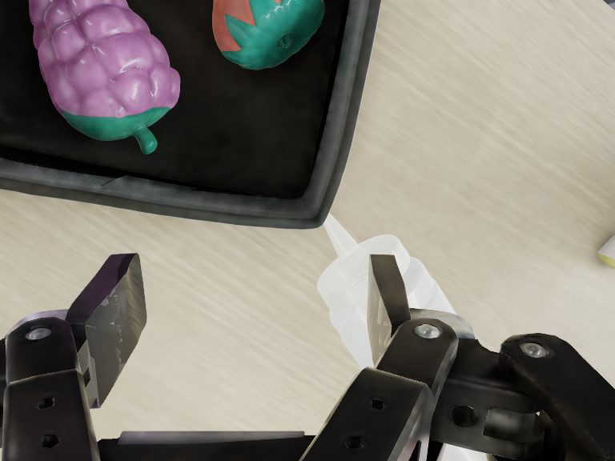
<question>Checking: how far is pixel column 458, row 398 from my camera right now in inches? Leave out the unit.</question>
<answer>4</answer>
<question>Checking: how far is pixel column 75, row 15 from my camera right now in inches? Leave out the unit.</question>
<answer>8</answer>
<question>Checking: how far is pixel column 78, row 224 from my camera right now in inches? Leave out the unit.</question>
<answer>11</answer>
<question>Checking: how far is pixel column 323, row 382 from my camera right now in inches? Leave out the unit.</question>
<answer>12</answer>
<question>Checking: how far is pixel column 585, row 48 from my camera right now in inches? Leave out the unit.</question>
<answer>11</answer>
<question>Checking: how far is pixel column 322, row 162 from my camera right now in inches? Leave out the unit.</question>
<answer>10</answer>
